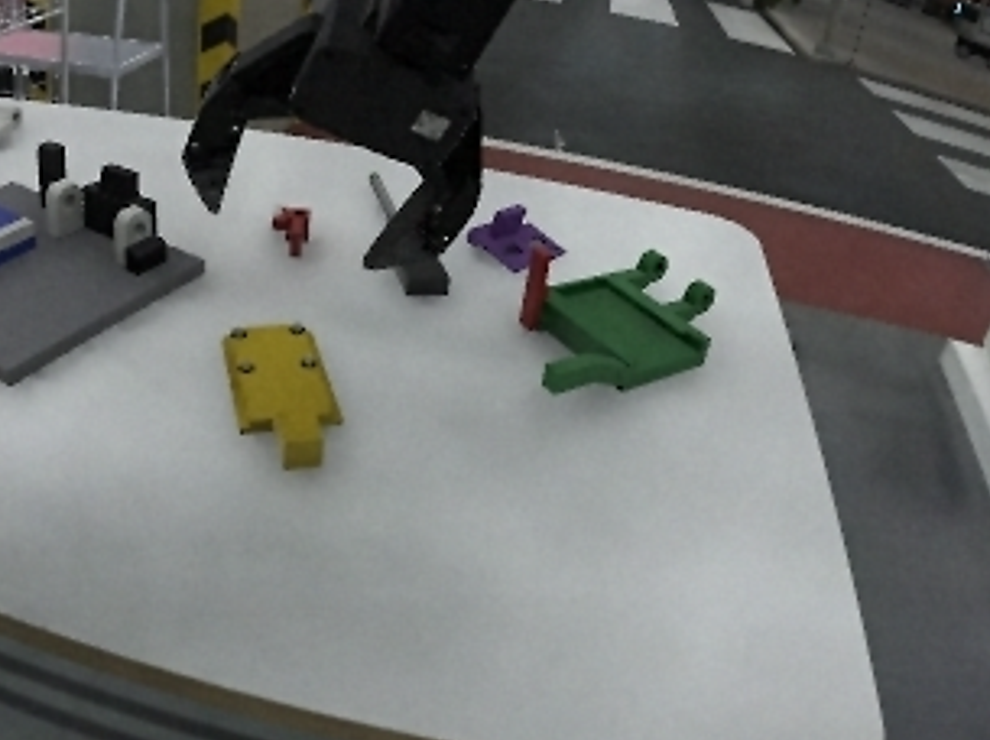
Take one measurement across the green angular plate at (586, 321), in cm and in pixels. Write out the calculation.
True span ≈ 11.3 cm
Opposite edges: (519, 320), (691, 325)
Span in pixels = √((691 - 519)² + (325 - 320)²) = 172 px
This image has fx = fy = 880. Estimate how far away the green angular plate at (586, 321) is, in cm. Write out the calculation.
Depth = focal length × true span / span in pixels = 880 × 11.3 / 172 = 57.8 cm
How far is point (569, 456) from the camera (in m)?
0.475
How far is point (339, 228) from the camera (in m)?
0.669
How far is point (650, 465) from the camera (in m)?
0.478
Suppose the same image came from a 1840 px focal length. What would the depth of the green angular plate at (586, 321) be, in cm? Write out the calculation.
Depth = focal length × true span / span in pixels = 1840 × 11.3 / 172 = 120.9 cm
